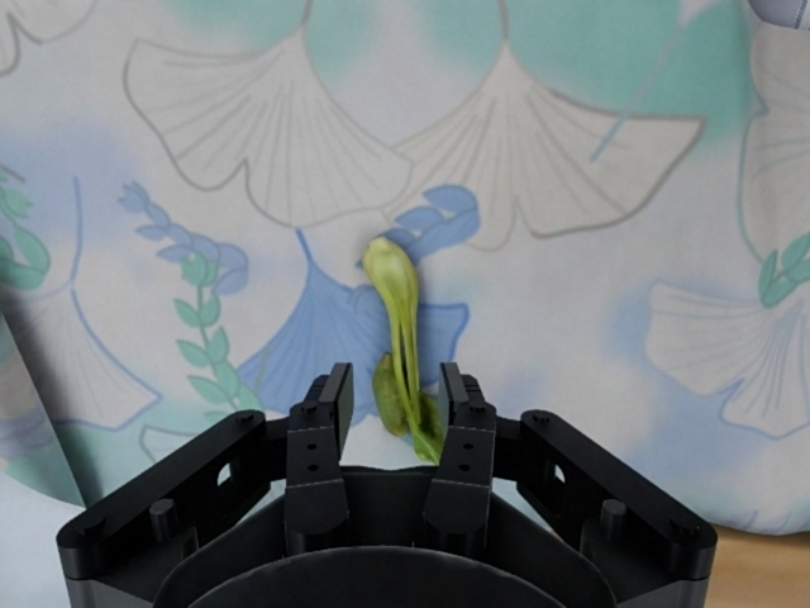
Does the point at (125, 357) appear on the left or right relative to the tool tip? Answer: Should be left.
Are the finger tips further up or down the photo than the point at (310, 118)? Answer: In the photo, the finger tips appear further down.
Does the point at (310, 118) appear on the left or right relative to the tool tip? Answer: Should be left.
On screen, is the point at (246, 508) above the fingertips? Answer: Nope.
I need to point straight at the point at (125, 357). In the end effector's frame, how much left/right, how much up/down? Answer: The in-plane displacement from the gripper axis to the point at (125, 357) amounts to 14.7cm to the left and 1.2cm down.
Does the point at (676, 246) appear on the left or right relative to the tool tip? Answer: Should be right.
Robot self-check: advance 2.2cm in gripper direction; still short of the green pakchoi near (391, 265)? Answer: Yep
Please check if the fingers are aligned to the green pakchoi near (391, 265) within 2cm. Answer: Nope
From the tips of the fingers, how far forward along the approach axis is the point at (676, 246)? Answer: 4.0cm ahead.
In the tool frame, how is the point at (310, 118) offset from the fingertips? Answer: You'd move 4.0cm to the left, 10.8cm up and 6.2cm forward.
